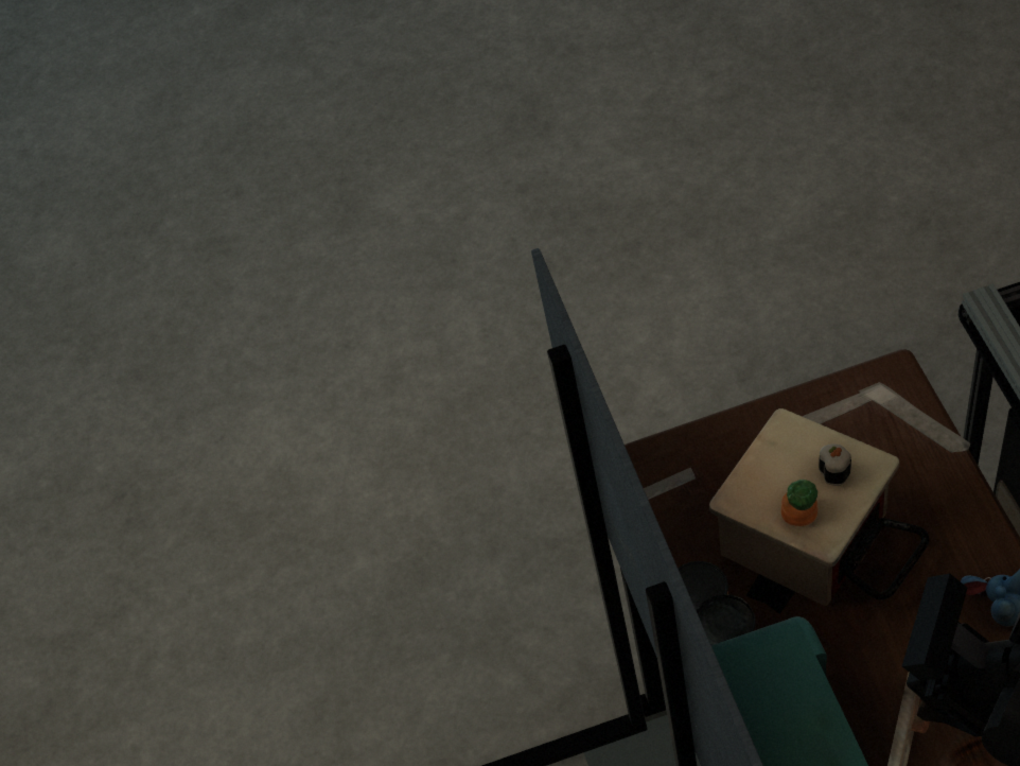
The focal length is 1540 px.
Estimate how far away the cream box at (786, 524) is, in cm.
164.4
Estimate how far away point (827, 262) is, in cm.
273.3
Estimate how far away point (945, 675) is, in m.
1.371
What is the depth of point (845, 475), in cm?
159.0
